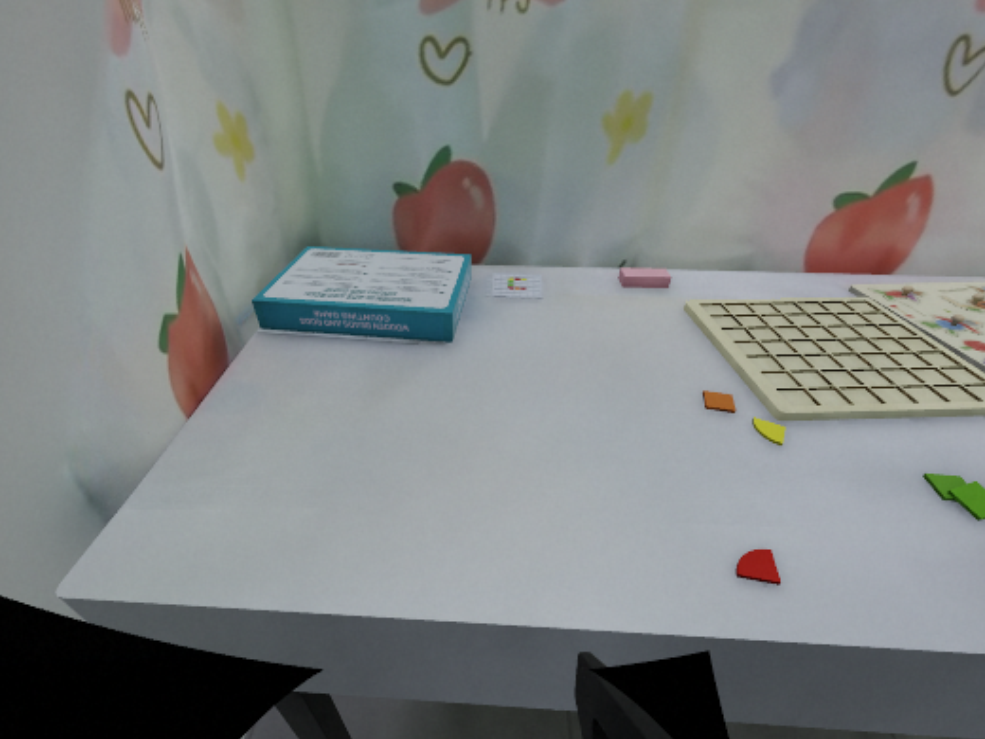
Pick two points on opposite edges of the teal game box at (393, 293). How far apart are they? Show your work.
Physical span ≈ 22.6 cm
Edge pixels: (265, 286), (465, 298)
Apparent span = √((465 - 265)² + (298 - 286)²) = 200 px
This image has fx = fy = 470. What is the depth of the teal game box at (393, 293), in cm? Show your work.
Depth = focal length · physical span / apparent span = 470 · 22.6 / 200 = 53.1 cm
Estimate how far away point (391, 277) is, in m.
0.550
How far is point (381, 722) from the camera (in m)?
0.903
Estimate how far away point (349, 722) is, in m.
0.903
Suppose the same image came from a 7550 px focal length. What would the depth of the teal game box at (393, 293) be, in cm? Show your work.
Depth = focal length · physical span / apparent span = 7550 · 22.6 / 200 = 853.1 cm
